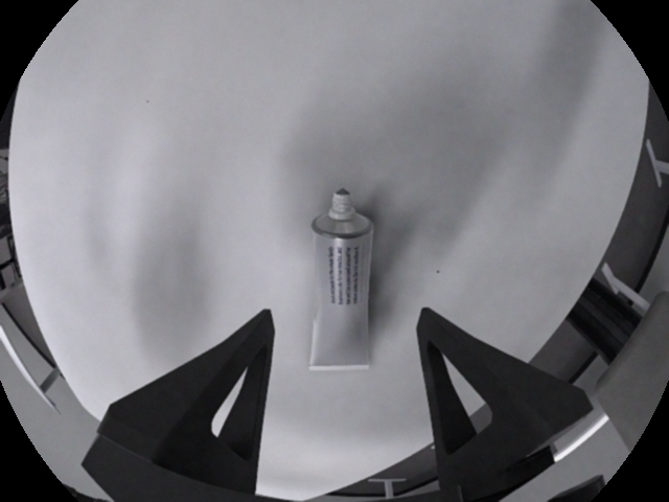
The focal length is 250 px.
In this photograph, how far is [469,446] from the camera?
1.96 inches

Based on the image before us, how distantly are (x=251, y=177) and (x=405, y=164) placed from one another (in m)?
0.10

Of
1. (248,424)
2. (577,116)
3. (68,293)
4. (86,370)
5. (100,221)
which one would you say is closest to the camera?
(248,424)

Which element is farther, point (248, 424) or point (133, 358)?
point (133, 358)

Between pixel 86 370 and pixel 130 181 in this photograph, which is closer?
pixel 130 181

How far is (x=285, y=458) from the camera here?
0.31 meters

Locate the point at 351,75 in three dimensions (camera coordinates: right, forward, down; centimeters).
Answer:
(1.0, 11.9, -10.2)

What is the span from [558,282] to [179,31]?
15.32 inches

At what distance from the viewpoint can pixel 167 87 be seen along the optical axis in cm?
11.6

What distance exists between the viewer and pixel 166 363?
21.8 centimetres

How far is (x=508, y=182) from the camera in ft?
0.46

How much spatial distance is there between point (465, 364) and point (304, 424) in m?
0.28

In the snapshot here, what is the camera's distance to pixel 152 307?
0.19 meters

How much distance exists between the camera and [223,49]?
109 millimetres

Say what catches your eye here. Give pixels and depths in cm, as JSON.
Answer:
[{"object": "silver toothpaste tube", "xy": [343, 327], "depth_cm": 15.7}]

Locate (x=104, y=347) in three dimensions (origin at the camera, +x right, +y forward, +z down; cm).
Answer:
(-32.7, 22.2, 13.7)

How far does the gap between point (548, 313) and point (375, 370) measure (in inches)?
7.78

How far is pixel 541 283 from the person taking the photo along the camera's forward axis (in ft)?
0.57
